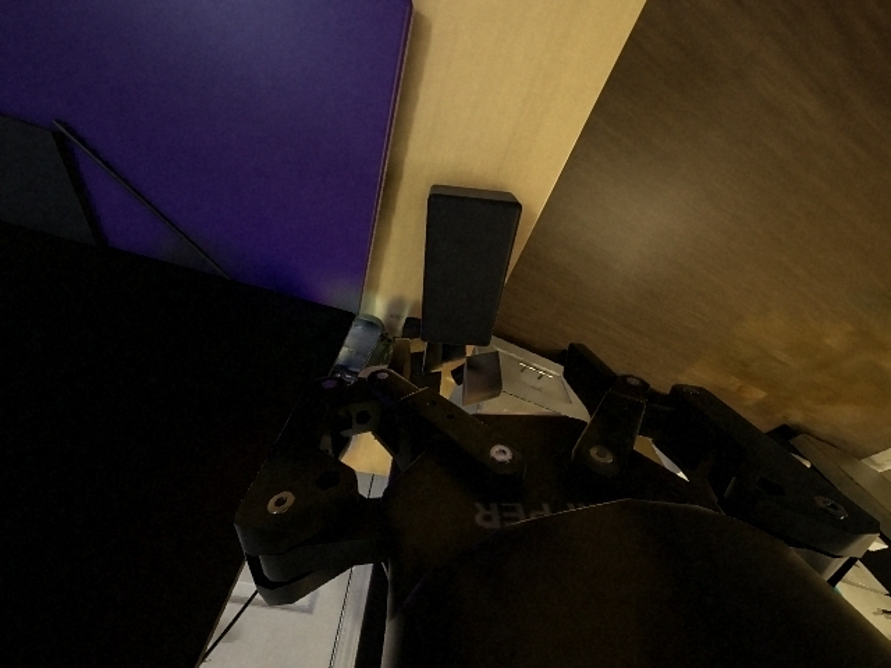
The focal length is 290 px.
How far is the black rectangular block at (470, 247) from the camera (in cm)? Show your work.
True size ≈ 14.6 cm
Edges: (462, 345), (476, 188)
Size in pixels = √((476 - 462)² + (345 - 188)²) = 158 px
Depth = focal length · true size / size in pixels = 290 · 14.6 / 158 = 26.8 cm
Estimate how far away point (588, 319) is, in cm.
121.5
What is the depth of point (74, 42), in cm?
19.1
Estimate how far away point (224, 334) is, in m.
0.238
